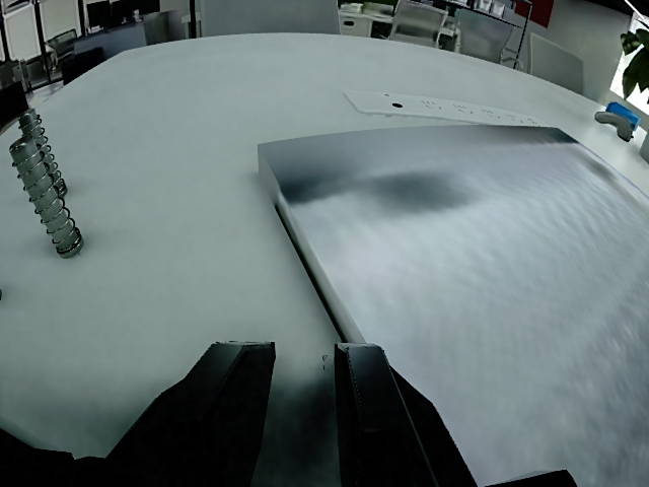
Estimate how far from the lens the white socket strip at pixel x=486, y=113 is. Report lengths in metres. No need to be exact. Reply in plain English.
0.30 meters.
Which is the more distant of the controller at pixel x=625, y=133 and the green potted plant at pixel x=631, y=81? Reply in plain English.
The controller is more distant.
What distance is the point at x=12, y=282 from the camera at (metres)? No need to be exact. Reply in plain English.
Somewhere near 0.10 meters.
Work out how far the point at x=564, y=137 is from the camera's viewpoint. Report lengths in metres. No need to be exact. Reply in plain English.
The camera is 0.26 meters from the point at x=564, y=137.
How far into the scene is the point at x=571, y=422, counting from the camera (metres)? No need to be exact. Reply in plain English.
Approximately 0.06 meters.
